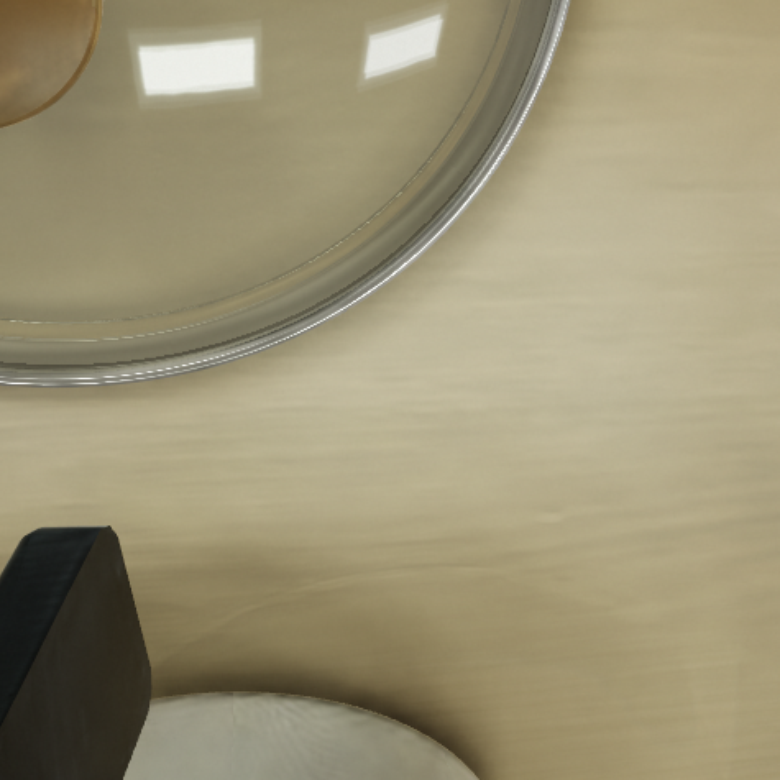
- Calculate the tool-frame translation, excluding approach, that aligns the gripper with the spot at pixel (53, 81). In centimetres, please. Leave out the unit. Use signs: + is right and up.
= [-6.0, 3.3]
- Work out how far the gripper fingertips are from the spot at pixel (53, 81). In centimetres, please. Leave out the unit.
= 8.1
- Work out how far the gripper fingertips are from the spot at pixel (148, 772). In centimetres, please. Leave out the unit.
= 17.3
